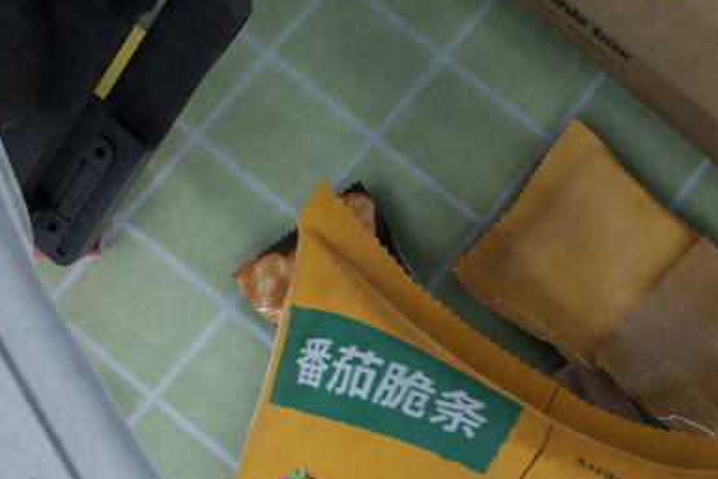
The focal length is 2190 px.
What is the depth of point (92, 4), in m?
0.59
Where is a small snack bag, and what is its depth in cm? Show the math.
Location: (556, 251)
Opposite edges: (519, 327), (637, 180)
Apparent span = √((637 − 519)² + (327 − 180)²) = 189 px
Physical span ≈ 6.5 cm
Depth = focal length × physical span / apparent span = 2190 × 6.5 / 189 = 75.3 cm
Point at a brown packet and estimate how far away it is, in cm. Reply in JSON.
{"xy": [702, 377], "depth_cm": 73.1}
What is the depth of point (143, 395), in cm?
72.3
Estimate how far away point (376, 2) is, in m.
0.77
